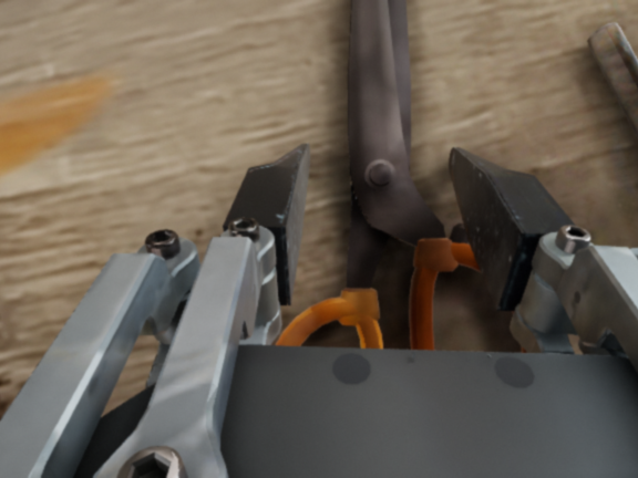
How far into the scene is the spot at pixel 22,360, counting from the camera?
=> Roughly 13.8 cm.
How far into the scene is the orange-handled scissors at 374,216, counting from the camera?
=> Roughly 12.7 cm.
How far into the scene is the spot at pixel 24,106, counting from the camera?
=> Roughly 14.2 cm.
